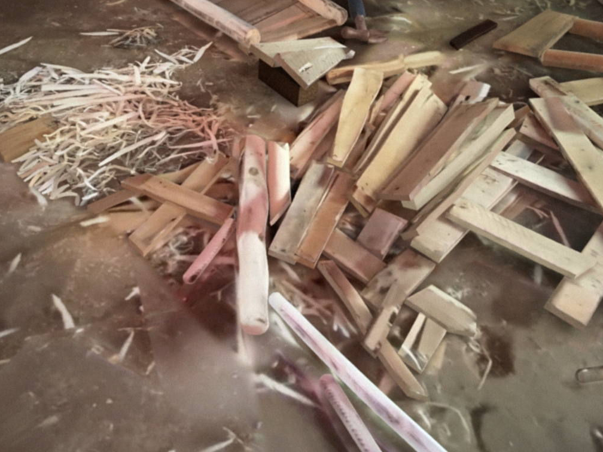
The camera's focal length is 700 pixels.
the point at (297,15) behind the point at (296,150) (depth): 0.31 m
range to the point at (417,116): 1.33 m
distance from the point at (430,318) to the point at (297,15): 0.83 m
range to the point at (430,318): 1.02 m
the point at (559,194) depth estimate: 1.22 m
the point at (322,112) camera range: 1.34 m
camera-to-point at (212,128) distance: 1.28 m
straight-line distance the point at (296,150) to the point at (559,194): 0.47 m
